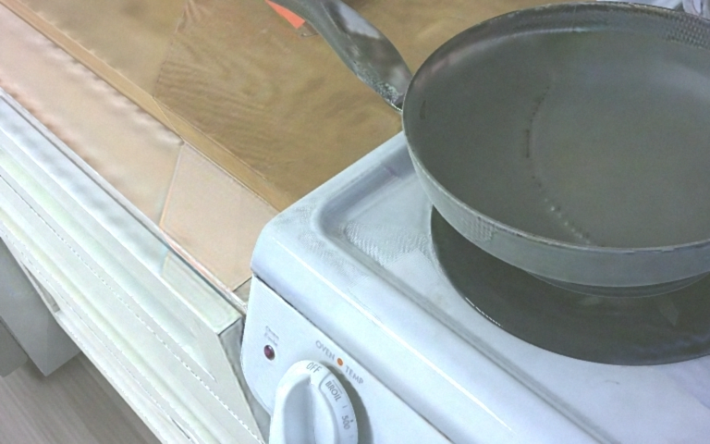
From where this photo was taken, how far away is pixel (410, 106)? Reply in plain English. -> Pixel (410, 106) sits 17.5 inches from the camera.
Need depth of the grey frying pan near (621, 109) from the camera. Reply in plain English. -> The camera sees the grey frying pan near (621, 109) at a depth of 19.1 inches.
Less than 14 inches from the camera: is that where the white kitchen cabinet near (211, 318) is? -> No.
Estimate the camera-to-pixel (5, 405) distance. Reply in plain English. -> The camera sees pixel (5, 405) at a depth of 59.2 inches.
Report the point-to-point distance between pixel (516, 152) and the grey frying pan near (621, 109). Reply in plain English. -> A string stretched from pixel (516, 152) to the grey frying pan near (621, 109) would measure 2.9 inches.
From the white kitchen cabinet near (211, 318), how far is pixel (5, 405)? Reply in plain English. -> A straight line from the white kitchen cabinet near (211, 318) to pixel (5, 405) would be 46.1 inches long.
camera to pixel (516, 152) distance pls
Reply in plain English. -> Along the camera's viewing axis, pixel (516, 152) is 18.4 inches out.
